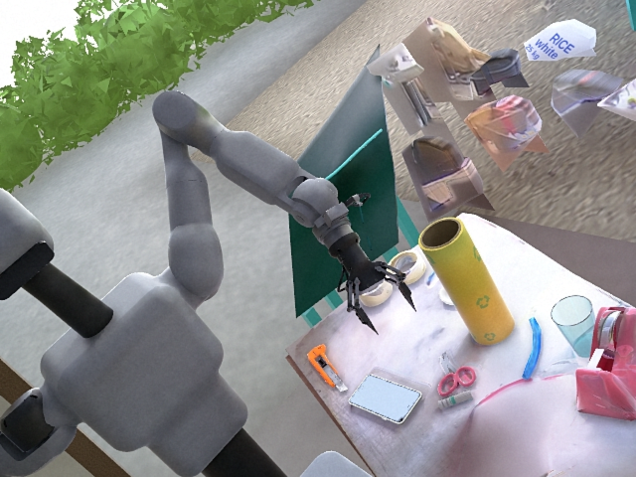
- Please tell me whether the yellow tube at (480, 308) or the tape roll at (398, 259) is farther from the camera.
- The tape roll.
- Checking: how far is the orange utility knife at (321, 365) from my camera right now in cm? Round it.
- 162 cm.
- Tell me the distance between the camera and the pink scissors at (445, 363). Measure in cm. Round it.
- 144 cm.
